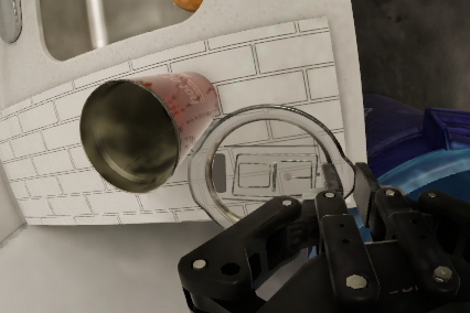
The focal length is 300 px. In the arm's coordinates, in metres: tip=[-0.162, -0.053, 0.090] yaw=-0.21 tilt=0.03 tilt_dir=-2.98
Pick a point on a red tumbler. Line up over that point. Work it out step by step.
Red tumbler: at (127, 143)
Where the gripper would land: (323, 112)
Gap right in the picture ≈ -0.181 m
Gap up in the picture ≈ -0.004 m
Picture right, in the arm's axes = (cos(yaw), sin(yaw)) = (cos(-0.21), sin(-0.21)) = (0.978, -0.208)
Picture up, in the arm's axes = (-sin(yaw), cos(yaw)) = (0.208, 0.978)
Move = gap right × picture right + gap up × picture up = -0.181 × (0.978, -0.208) + (-0.004) × (0.208, 0.978) = (-0.178, 0.034) m
Target = tip + move = (-0.162, -0.053) + (-0.178, 0.034) = (-0.340, -0.019) m
Distance to move = √((-0.178)² + 0.034²) = 0.181 m
Lined up already (within 0.02 m)? 0.181 ≥ 0.02, so no
